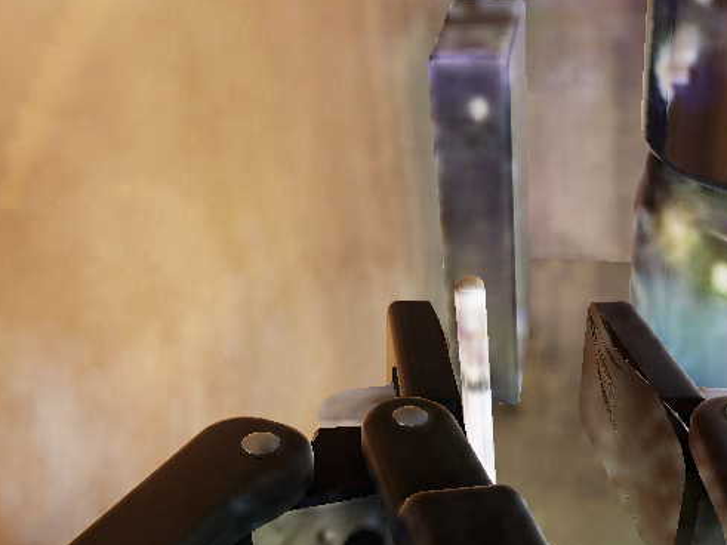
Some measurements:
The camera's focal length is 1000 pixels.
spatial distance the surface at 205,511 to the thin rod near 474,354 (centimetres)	8
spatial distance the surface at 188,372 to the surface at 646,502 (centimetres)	7
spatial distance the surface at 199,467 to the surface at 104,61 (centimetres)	5
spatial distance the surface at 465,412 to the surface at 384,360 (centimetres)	8
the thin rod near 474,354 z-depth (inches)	7
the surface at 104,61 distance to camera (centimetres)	12
